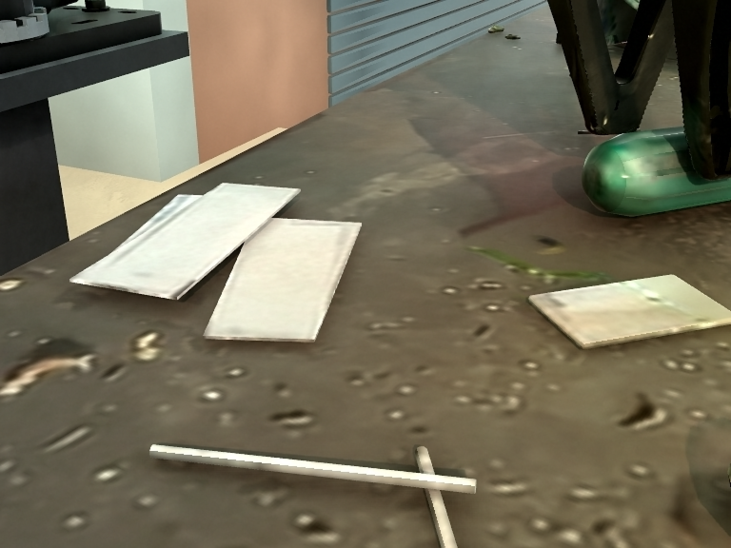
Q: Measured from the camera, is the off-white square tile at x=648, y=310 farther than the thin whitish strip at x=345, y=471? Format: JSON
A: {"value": true}
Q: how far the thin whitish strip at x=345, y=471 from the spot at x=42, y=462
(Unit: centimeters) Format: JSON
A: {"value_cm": 4.3}
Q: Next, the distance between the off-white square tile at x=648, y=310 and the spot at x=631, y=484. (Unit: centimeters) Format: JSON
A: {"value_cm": 5.1}
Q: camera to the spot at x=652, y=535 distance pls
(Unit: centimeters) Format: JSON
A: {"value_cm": 10.8}
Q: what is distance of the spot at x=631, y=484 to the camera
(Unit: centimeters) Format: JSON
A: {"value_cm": 11.7}
